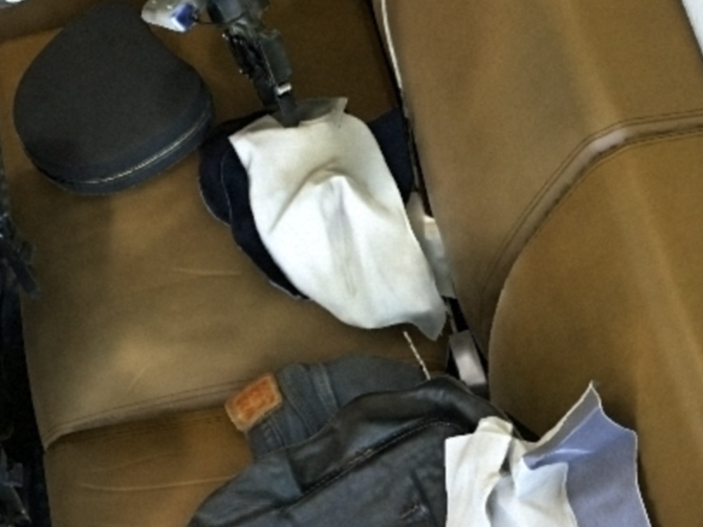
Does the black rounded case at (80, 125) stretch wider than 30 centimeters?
no
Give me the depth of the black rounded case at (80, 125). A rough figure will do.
194 centimeters
